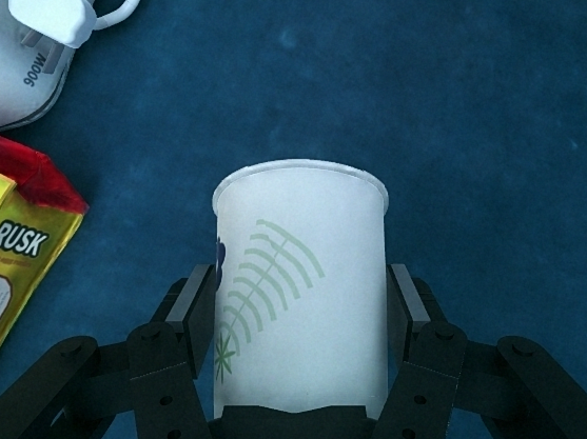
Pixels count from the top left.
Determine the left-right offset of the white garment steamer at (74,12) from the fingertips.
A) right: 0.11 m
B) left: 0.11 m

B)

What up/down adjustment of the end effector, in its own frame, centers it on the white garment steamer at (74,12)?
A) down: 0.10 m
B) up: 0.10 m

B)

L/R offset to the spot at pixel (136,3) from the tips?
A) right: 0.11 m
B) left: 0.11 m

B)

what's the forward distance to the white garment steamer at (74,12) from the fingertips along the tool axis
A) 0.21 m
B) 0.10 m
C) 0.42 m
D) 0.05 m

B)

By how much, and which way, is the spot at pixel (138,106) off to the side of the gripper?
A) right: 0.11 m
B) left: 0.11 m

B)

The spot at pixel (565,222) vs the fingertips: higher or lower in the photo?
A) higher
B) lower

A)

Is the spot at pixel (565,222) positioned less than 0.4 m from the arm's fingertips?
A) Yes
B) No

A)

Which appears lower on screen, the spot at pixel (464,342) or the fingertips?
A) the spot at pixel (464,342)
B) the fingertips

A)

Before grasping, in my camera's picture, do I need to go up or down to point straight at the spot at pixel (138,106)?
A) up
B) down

A)

